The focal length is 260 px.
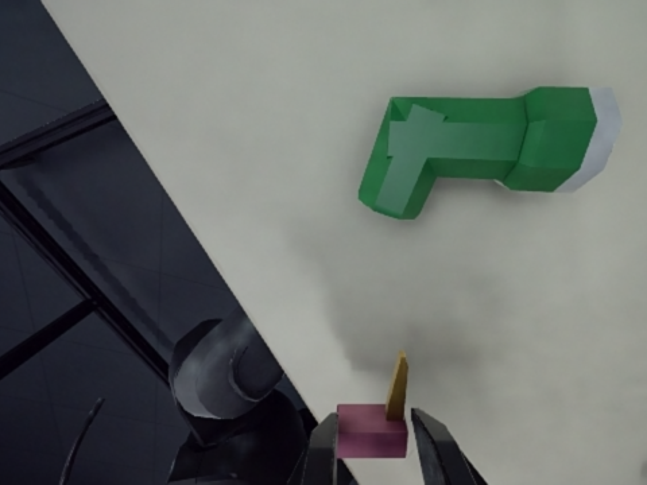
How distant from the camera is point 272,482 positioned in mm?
281

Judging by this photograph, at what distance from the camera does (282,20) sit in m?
0.084

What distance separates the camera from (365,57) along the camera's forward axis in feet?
0.278

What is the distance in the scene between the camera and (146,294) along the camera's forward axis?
45.59 inches

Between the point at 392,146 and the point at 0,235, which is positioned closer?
the point at 392,146

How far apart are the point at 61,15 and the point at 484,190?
0.153 meters

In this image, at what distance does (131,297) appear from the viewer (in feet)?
3.843

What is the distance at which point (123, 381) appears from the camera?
4.627ft

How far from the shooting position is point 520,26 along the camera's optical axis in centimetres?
7.5

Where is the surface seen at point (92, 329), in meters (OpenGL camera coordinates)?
(-0.973, -0.374, -1.271)

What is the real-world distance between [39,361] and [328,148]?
6.289ft

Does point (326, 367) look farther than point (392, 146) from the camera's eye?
Yes

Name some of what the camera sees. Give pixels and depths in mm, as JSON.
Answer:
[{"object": "pipe bend", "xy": [534, 158], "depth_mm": 63}, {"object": "pink block", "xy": [363, 438], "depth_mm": 102}]

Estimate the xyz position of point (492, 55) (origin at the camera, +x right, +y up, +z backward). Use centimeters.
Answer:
(5.6, 6.1, -7.9)

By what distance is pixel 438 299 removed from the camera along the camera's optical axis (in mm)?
121

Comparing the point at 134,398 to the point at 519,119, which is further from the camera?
the point at 134,398

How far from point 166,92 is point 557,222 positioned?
15.8 centimetres

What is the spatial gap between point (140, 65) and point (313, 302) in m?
0.109
